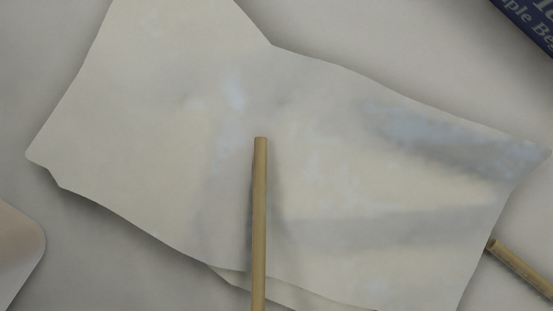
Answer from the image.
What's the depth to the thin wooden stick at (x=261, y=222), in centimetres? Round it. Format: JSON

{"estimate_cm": 17}

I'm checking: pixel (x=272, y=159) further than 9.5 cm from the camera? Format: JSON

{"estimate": true}

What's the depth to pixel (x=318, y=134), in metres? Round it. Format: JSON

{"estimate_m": 0.18}

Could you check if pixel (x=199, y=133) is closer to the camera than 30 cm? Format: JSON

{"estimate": true}

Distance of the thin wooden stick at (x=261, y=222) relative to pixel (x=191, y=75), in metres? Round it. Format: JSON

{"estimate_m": 0.06}

